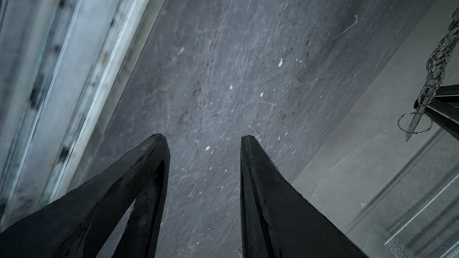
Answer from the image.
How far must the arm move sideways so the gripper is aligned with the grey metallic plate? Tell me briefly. Best guess: 0.215 m right.
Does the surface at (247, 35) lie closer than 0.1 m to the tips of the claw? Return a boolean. False
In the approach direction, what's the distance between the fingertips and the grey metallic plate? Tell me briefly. Approximately 0.142 m.
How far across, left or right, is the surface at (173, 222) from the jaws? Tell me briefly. 0.088 m left.
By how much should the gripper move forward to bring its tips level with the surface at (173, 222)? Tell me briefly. Estimated 0.130 m.
